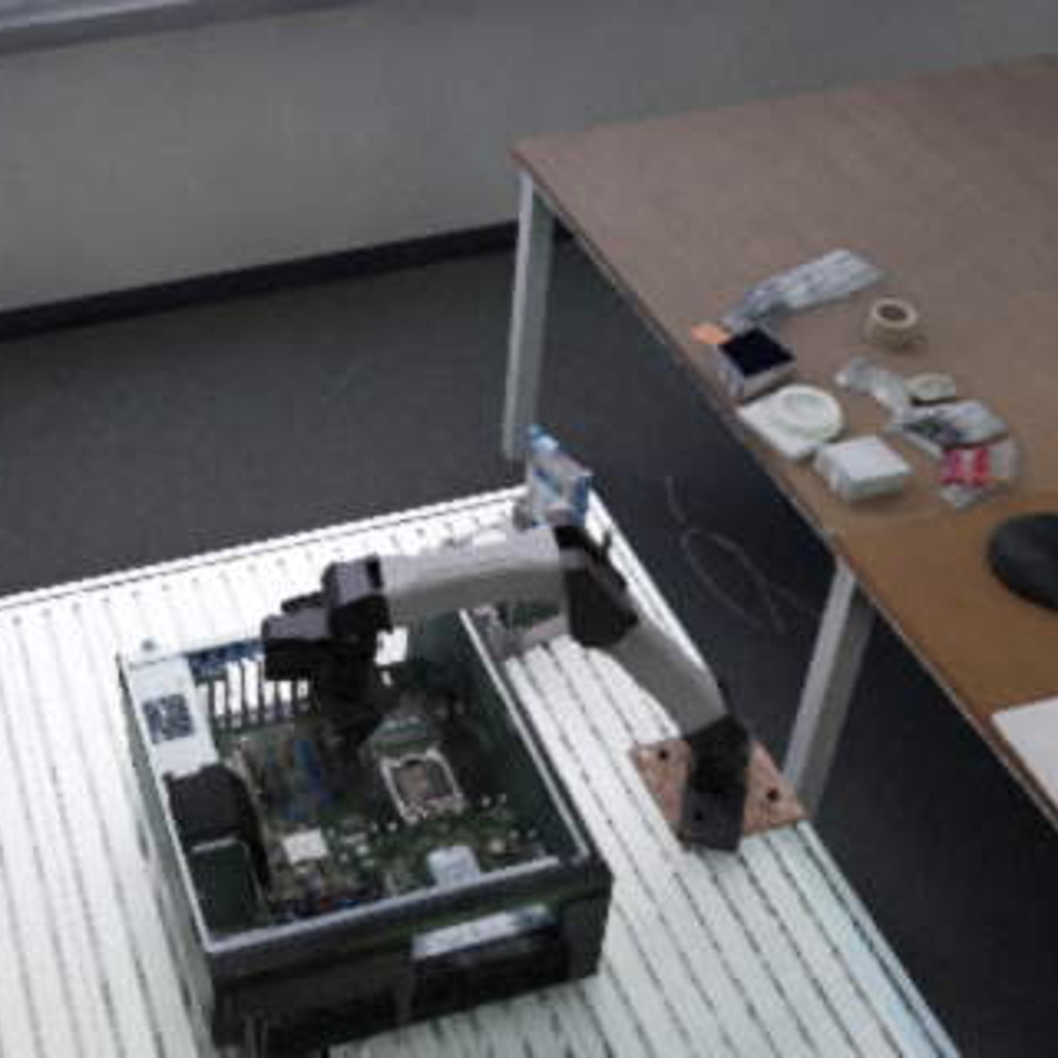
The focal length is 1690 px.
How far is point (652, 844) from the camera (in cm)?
193.1
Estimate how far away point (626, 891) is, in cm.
188.5
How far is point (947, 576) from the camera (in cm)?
235.8
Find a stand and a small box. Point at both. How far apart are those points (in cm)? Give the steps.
Stand: at (1046, 547), depth ≈ 236.8 cm
Small box: at (851, 457), depth ≈ 249.4 cm
Offset across the image ≈ 26.8 cm
Depth offset = 249.4 - 236.8 = 12.6 cm
Straight-line distance = √(offset across the image² + depth offset²) = √(26.8² + 12.6²) = 29.6 cm
